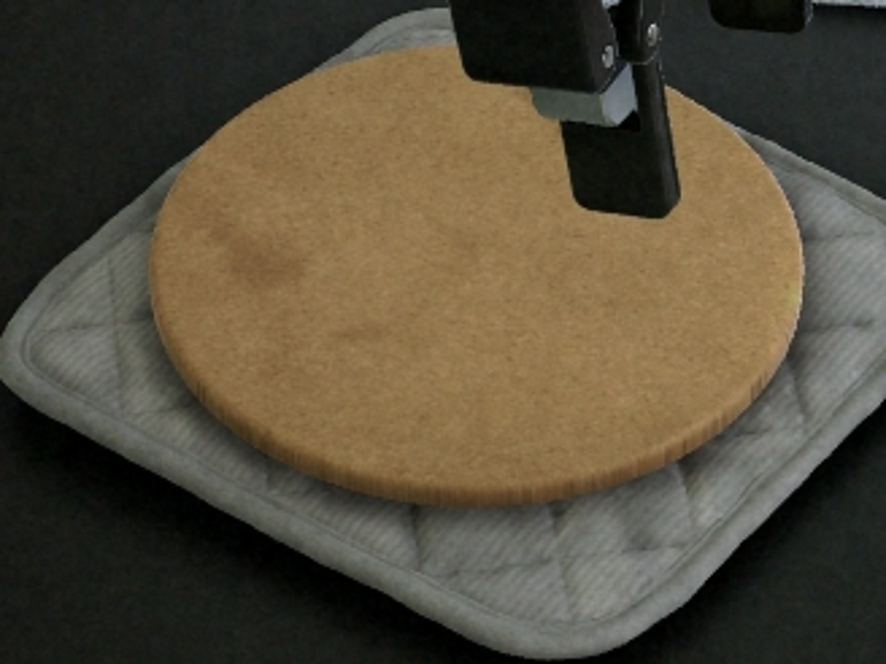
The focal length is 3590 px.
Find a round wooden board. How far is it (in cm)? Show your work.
Position in the image: (479, 287)
Edge pixels: (157, 222), (789, 342)
Apparent size = √((789 − 157)² + (342 − 222)²) = 643 px
Actual size ≈ 18.2 cm
Distance = focal length × actual size ÷ apparent size = 3590 × 18.2 ÷ 643 = 101.6 cm
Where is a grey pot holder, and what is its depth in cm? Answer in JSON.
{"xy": [863, 271], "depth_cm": 102.5}
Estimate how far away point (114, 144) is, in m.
1.077
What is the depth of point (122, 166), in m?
1.070
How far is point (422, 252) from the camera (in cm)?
100.9
